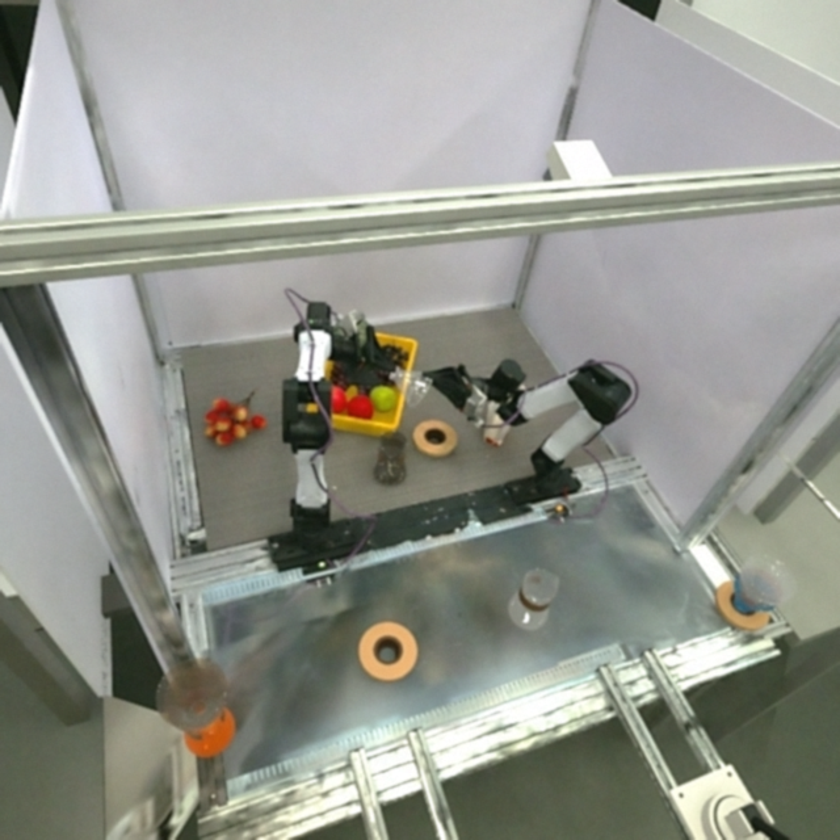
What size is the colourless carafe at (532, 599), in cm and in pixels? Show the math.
Actual size ≈ 14.1 cm
Opposite edges: (522, 627), (543, 569)
Size in the image = √((543 − 522)² + (627 − 569)²) = 62 px
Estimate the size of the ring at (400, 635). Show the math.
Actual size ≈ 11.9 cm
Opposite edges: (374, 678), (400, 626)
Size in the image = √((400 − 374)² + (678 − 626)²) = 58 px
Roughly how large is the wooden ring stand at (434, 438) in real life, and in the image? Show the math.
Actual size ≈ 11.7 cm
Opposite edges: (413, 438), (456, 438)
Size in the image = 456 − 413 = 43 px
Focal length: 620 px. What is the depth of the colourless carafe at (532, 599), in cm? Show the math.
Depth = focal length × actual size ÷ size in the image = 620 × 14.1 ÷ 62 = 141.0 cm
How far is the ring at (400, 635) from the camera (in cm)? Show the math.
Depth = focal length × actual size ÷ size in the image = 620 × 11.9 ÷ 58 = 127.2 cm
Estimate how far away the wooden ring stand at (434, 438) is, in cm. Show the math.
Depth = focal length × actual size ÷ size in the image = 620 × 11.7 ÷ 43 = 168.7 cm
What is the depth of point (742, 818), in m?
1.043
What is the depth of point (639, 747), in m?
1.211
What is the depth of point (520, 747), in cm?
121.0
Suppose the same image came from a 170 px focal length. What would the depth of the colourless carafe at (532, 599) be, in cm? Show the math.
Depth = focal length × actual size ÷ size in the image = 170 × 14.1 ÷ 62 = 38.7 cm
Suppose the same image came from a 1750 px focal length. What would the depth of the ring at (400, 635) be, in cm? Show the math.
Depth = focal length × actual size ÷ size in the image = 1750 × 11.9 ÷ 58 = 359.1 cm
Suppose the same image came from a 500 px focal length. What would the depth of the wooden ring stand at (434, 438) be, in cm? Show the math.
Depth = focal length × actual size ÷ size in the image = 500 × 11.7 ÷ 43 = 136.0 cm
